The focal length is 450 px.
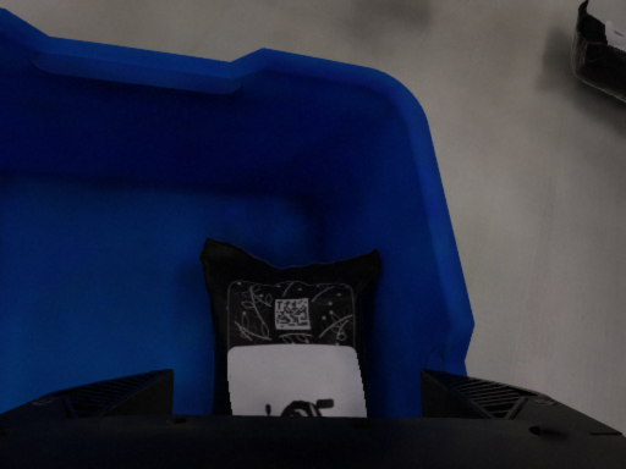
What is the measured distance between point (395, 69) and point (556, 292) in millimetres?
185

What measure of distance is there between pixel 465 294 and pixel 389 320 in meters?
0.037

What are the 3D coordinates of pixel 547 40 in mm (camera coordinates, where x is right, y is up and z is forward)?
(201, 166, 387)

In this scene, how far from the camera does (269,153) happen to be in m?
0.220

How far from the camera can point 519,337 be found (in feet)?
0.870

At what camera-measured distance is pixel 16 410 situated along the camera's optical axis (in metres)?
0.109

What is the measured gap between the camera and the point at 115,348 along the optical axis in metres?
0.198

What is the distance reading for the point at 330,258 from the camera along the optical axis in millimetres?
238

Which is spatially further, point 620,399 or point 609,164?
point 609,164

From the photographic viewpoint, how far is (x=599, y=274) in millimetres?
303

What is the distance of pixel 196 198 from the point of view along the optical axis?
0.773 ft

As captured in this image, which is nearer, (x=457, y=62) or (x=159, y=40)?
(x=159, y=40)

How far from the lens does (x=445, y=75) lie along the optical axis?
332 mm

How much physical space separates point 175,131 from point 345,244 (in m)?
0.097

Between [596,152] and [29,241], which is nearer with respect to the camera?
[29,241]

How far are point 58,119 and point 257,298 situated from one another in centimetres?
11.1

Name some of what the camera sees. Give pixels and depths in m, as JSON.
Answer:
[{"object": "black packet", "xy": [286, 327], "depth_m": 0.184}]

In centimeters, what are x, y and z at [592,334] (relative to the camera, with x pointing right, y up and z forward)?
(17.5, -6.2, 28.2)
